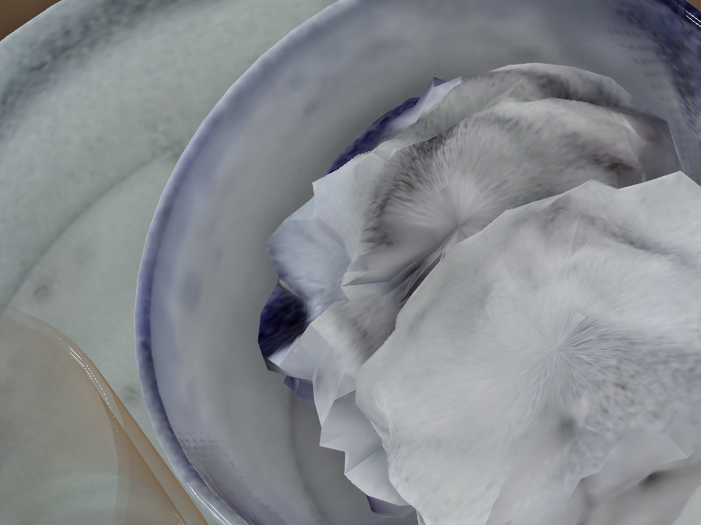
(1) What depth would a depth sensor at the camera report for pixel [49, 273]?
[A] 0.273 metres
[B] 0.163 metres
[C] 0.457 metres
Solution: [C]
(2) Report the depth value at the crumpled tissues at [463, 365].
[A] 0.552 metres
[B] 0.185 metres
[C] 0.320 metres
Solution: [C]
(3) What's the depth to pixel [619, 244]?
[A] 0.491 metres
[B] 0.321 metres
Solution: [B]
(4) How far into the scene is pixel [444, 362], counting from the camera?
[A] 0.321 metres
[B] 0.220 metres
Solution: [A]
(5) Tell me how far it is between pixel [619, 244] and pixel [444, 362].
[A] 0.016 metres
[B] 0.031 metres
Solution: [B]
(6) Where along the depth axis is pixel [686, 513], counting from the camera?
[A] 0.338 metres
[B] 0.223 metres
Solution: [A]
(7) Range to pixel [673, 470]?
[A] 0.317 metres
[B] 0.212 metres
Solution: [A]
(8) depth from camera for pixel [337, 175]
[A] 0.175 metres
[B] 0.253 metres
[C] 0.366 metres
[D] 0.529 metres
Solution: [C]
